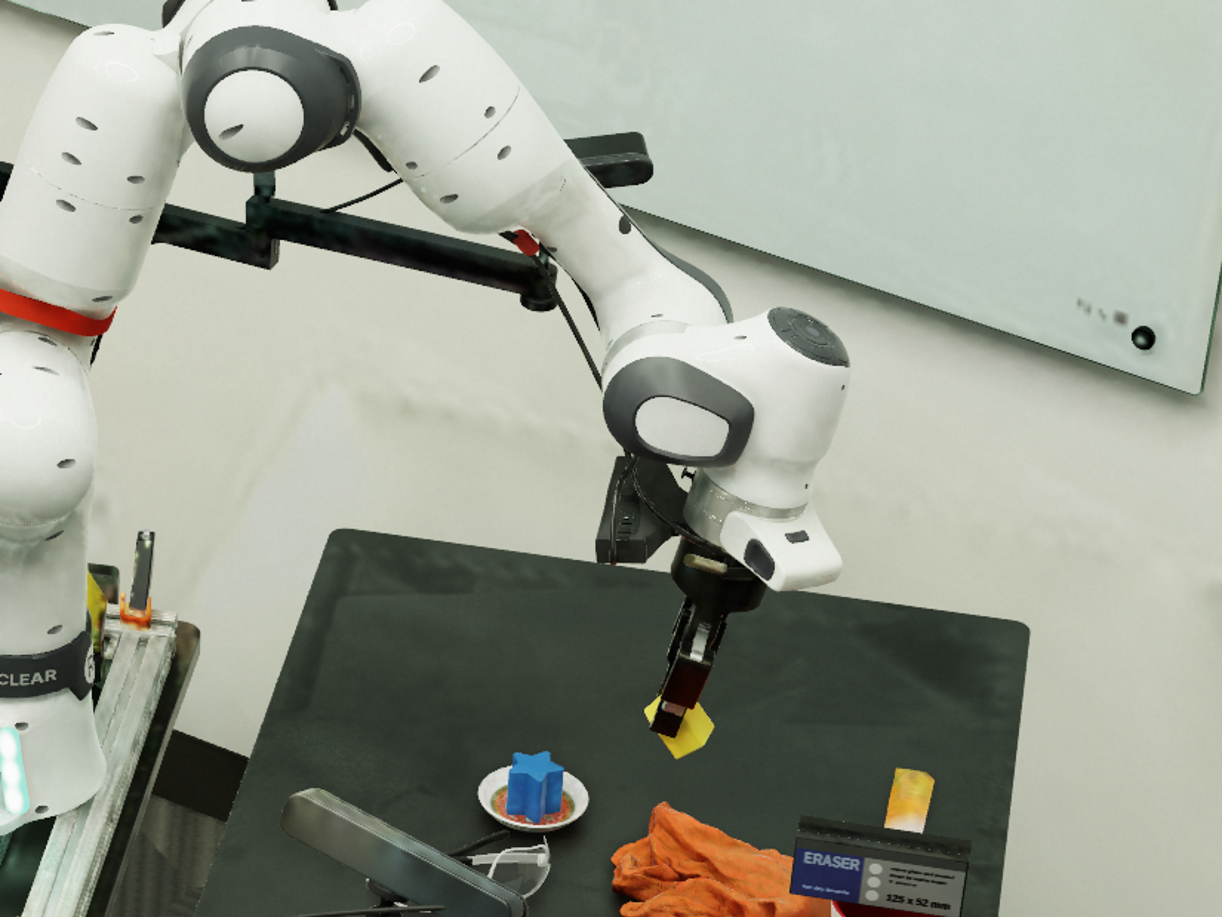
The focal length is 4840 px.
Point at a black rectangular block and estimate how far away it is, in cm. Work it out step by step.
Position in the image: (919, 883)
Edges: (794, 854), (967, 879)
Apparent span = sqrt((967 - 794)^2 + (879 - 854)^2) = 175 px
Physical span ≈ 12.7 cm
Depth = focal length * physical span / apparent span = 4840 * 12.7 / 175 = 351.2 cm
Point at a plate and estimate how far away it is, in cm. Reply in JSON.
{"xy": [498, 782], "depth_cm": 380.1}
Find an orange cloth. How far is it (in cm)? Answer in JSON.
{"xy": [728, 908], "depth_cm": 367.9}
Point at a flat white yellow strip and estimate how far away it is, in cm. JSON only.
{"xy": [916, 802], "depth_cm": 384.2}
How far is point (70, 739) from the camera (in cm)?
369.4
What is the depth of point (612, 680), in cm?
395.7
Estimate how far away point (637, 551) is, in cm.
359.1
